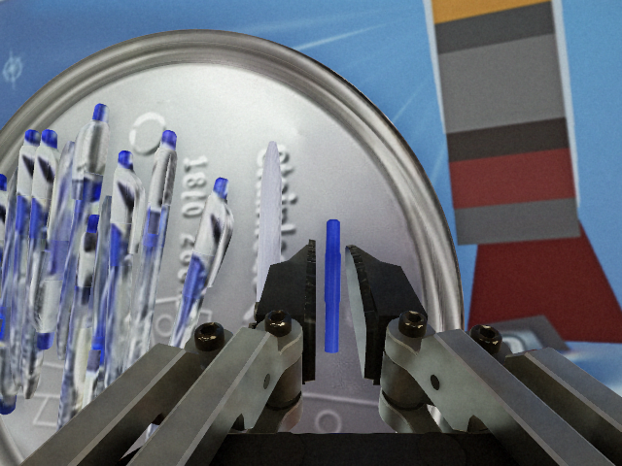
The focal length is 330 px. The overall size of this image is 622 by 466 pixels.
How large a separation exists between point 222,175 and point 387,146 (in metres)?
0.077

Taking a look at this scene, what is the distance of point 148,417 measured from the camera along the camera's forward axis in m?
0.045

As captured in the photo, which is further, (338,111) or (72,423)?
(338,111)

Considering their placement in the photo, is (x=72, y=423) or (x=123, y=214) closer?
(x=72, y=423)

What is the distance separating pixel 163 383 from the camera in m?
0.047

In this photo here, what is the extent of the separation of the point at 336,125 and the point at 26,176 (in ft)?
0.521

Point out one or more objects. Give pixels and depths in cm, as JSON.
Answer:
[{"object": "blue stepped cylinder", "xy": [330, 323], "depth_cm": 14.0}, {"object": "pen", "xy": [42, 187], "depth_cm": 16.5}]

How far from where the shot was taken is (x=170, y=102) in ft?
0.547

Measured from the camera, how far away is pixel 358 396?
0.142m

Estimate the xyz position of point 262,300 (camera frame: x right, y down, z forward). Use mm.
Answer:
(-12, 16, 81)

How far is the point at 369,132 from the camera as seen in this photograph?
14.2cm

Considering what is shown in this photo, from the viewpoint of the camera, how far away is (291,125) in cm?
15.3

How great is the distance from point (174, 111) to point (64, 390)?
14.4 cm

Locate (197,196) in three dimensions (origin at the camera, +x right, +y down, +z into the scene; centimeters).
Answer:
(-5.5, -1.8, 16.1)

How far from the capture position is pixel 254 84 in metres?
0.158

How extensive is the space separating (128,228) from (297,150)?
0.088 metres

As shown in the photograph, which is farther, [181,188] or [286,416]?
[181,188]

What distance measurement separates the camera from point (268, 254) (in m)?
0.142
